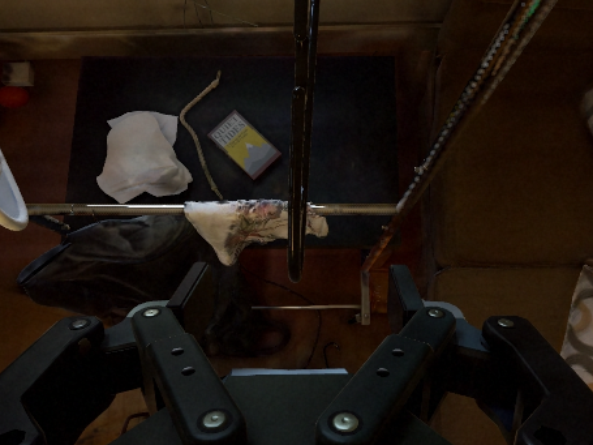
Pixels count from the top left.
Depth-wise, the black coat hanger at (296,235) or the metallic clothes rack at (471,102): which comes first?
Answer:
The black coat hanger, it seems.
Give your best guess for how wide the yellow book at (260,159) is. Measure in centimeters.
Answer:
Just about 10.8 cm.
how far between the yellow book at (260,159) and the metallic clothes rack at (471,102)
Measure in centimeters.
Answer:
It comes to 90.1 cm.
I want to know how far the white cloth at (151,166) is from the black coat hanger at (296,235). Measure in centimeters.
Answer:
I get 113.3 cm.
